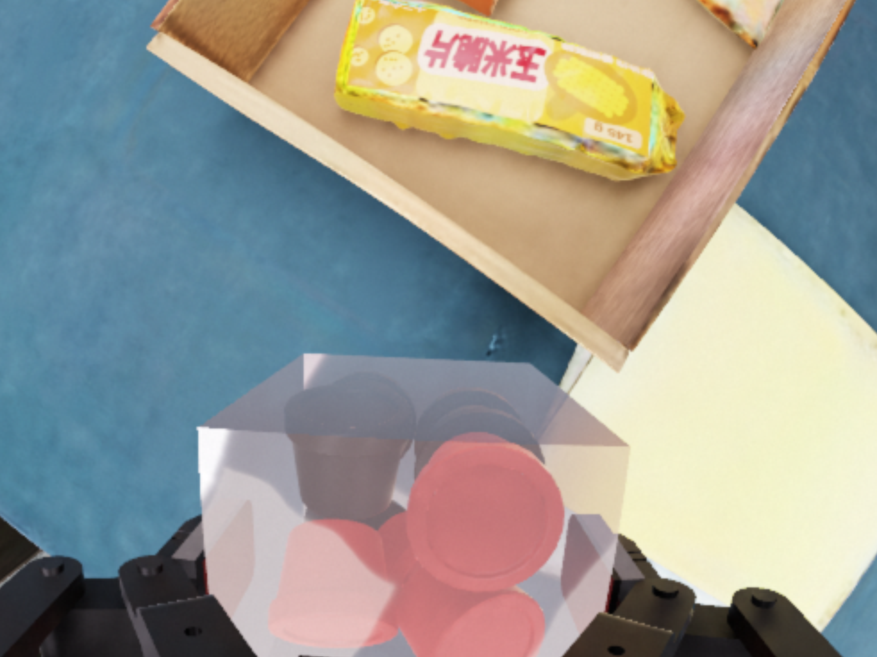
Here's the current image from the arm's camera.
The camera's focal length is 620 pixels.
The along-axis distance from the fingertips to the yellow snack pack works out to 16 centimeters.
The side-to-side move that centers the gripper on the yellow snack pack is 4 centimeters to the right.
